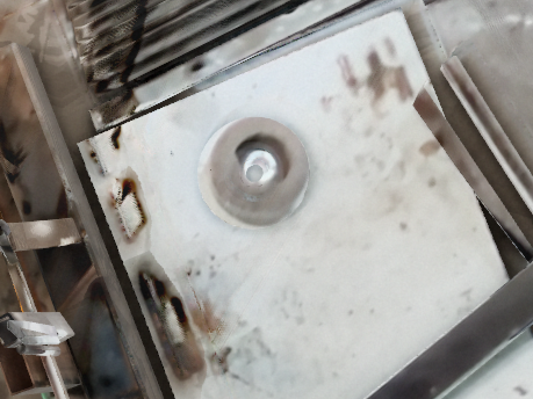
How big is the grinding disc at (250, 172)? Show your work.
Actual span ~ 10.0 cm
Edges: (197, 172), (310, 172)
Span in the image = 310 - 197 = 113 px
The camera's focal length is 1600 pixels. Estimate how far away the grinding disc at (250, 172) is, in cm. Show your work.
Distance from the camera = focal length * actual span / span in the image = 1600 * 10.0 / 113 = 141.6 cm
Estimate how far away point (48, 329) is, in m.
1.251
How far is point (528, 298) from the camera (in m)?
1.361
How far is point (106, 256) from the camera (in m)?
1.414
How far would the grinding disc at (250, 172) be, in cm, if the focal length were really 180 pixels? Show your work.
Distance from the camera = focal length * actual span / span in the image = 180 * 10.0 / 113 = 15.9 cm
